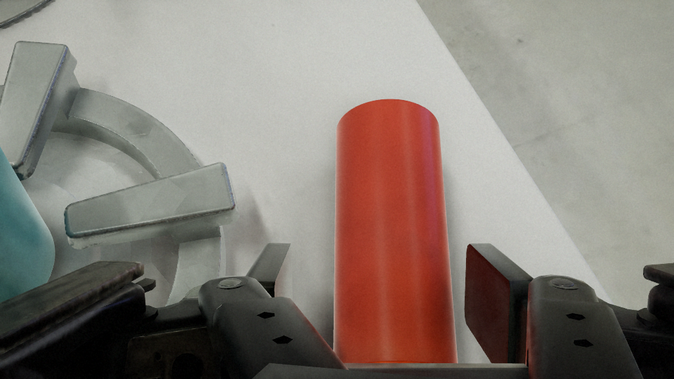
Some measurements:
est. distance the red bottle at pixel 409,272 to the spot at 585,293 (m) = 0.056
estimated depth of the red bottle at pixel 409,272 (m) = 0.152
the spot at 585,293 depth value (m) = 0.102
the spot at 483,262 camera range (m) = 0.136
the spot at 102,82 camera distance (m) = 0.216
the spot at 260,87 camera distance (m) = 0.222
